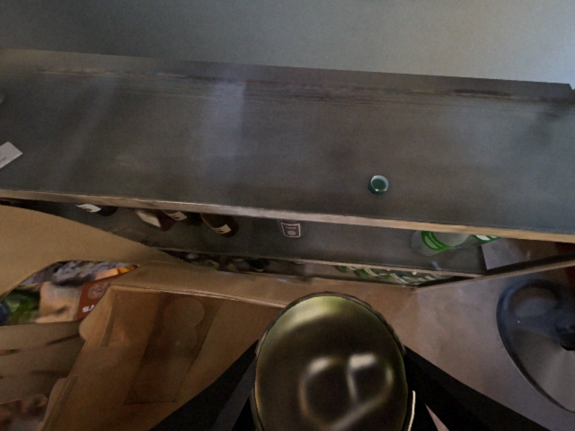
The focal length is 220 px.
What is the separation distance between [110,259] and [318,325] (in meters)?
0.46

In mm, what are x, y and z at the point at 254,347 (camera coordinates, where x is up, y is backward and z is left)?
(-51, -84, 11)

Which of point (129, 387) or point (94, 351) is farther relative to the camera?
point (129, 387)

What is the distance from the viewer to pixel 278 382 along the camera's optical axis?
3.03 inches

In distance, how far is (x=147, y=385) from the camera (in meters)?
0.45

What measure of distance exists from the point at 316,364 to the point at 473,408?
0.05 m

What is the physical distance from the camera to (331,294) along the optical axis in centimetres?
8.5

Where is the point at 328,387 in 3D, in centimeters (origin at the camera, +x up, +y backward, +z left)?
(-6.0, -7.5, -1.5)

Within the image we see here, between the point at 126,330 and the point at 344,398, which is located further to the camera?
the point at 126,330

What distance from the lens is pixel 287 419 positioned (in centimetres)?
7.3

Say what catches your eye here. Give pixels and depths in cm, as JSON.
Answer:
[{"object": "small white sachet", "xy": [9, 150], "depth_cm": 38.6}]

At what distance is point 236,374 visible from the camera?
0.215 ft

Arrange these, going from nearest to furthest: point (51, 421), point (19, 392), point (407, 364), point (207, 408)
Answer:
point (207, 408) < point (407, 364) < point (51, 421) < point (19, 392)

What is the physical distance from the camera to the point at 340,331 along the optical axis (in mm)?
81

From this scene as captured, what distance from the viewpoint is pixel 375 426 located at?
0.07m

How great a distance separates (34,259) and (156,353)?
264 millimetres

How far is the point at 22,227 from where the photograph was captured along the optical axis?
0.32 metres

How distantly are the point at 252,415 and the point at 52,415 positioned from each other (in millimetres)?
427
